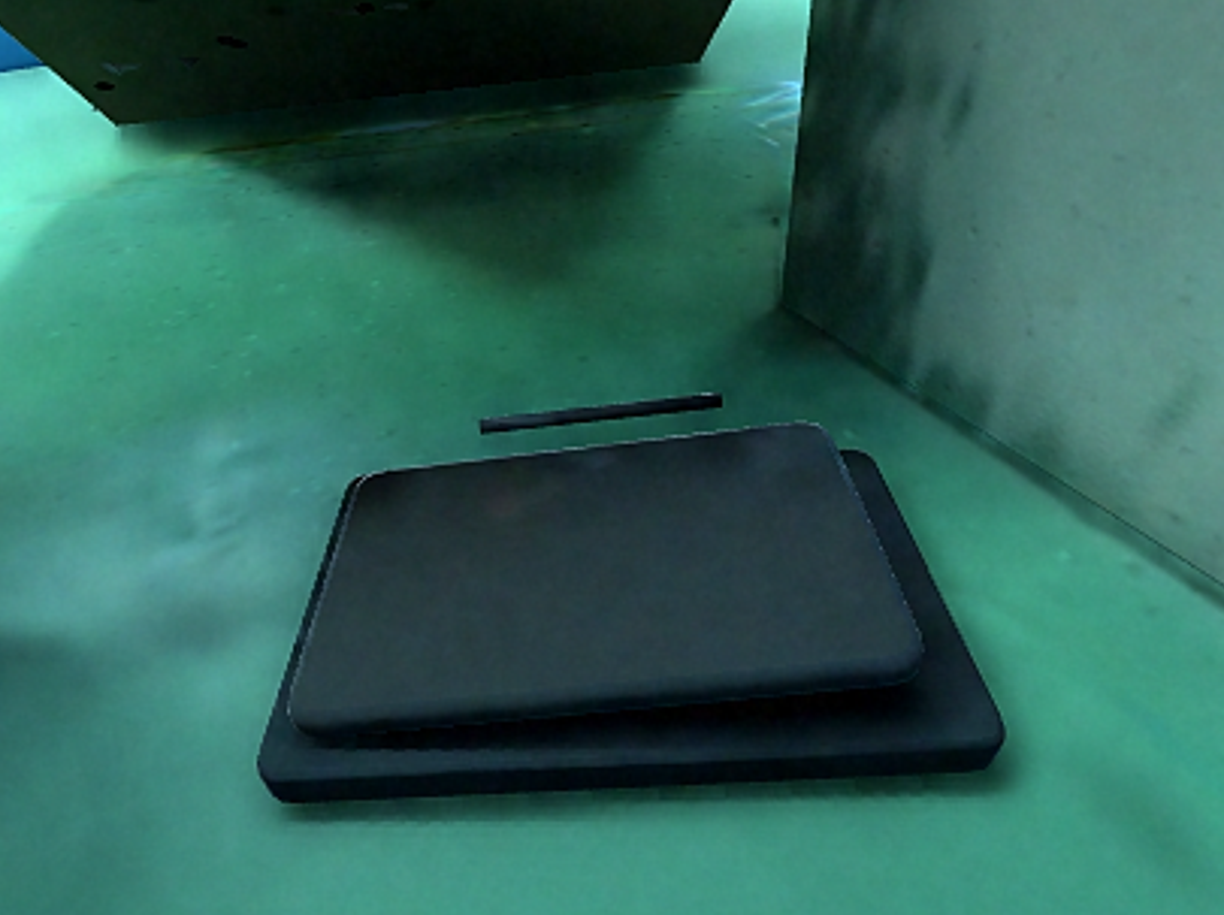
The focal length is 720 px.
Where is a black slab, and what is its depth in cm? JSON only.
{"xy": [424, 614], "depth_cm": 18.5}
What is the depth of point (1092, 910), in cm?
14.9
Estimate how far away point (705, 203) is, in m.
0.436
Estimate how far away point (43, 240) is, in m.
0.443
